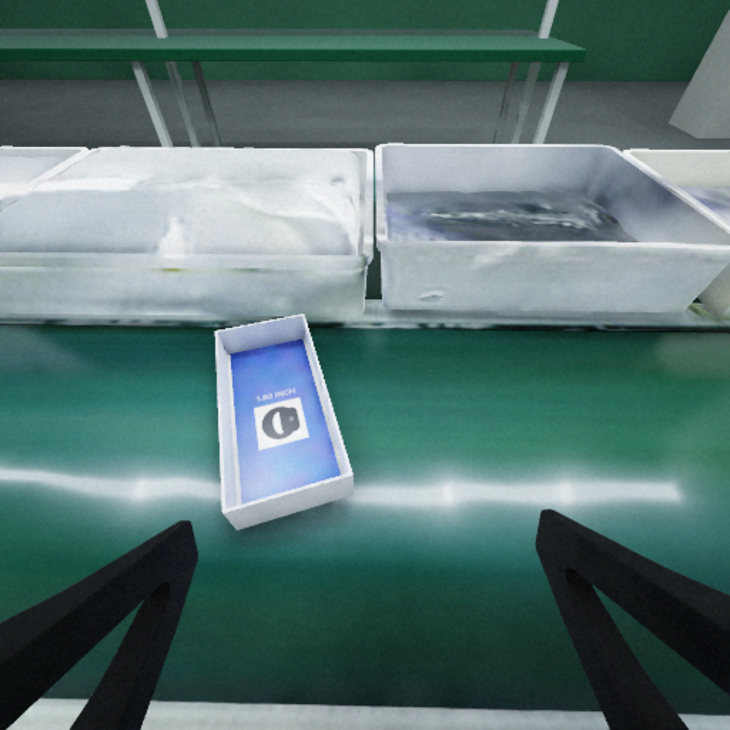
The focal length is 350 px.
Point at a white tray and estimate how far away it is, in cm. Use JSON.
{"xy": [284, 328], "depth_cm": 28.8}
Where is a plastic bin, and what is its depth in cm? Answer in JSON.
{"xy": [181, 294], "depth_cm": 30.4}
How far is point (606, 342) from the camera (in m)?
0.302
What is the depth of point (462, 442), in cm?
23.8
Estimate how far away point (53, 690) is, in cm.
15.5
